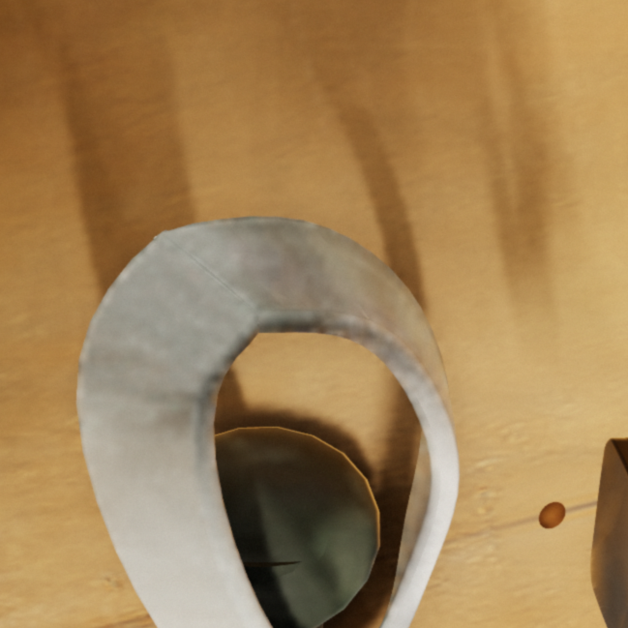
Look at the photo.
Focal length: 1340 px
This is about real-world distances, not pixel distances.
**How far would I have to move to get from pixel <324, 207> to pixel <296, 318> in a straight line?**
Roughly 5.8 centimetres.

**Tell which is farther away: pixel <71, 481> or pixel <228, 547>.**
Pixel <71, 481>.

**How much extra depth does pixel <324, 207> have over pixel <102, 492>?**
Roughly 3.3 centimetres.

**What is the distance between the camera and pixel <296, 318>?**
Roughly 15.2 centimetres.

